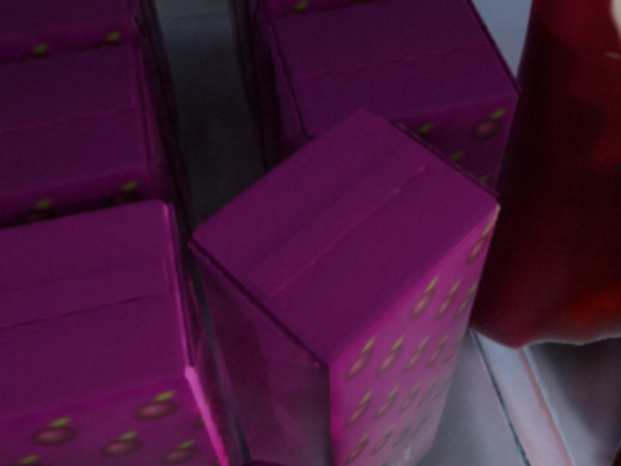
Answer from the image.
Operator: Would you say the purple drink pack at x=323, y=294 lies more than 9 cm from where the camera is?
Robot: Yep.
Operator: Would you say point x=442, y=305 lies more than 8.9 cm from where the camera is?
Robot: Yep.
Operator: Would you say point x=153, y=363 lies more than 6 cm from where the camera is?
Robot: Yep.
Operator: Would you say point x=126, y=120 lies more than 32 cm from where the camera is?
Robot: Nope.
